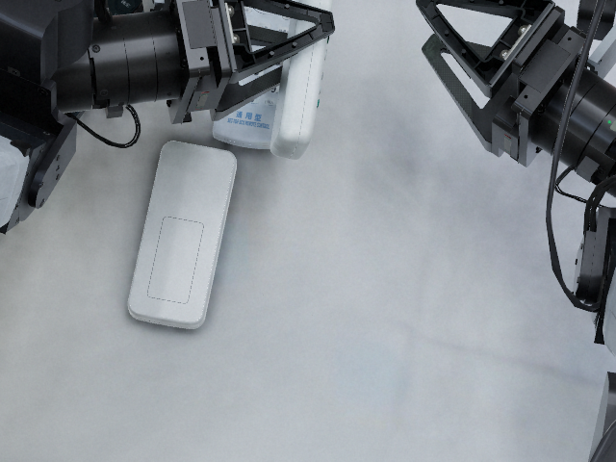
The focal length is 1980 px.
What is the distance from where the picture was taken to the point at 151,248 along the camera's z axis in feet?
4.547

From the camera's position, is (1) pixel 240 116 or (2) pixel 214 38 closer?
(2) pixel 214 38

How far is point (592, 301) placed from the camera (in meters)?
1.171

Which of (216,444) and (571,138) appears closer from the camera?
(571,138)

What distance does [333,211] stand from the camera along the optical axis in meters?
1.414

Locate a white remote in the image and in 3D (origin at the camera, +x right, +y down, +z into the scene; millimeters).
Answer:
[305, 90], at (-2, -88, 1245)

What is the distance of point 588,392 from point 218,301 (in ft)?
0.877

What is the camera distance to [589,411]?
1.376m

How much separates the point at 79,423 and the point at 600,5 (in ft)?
1.588

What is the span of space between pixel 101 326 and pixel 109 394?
0.159 feet

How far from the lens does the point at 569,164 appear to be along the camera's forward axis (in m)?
1.215

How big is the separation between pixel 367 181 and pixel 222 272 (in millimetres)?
123

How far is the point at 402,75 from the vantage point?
1442 mm

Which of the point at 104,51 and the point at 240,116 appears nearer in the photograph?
the point at 104,51

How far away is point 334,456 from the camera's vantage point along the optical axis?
136.6cm

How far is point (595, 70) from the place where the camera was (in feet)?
3.993

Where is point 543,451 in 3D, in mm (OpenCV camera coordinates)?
(163, 153, 1368)

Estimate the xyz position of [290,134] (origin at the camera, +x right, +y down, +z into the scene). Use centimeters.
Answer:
(-1.1, -6.1, 123.9)
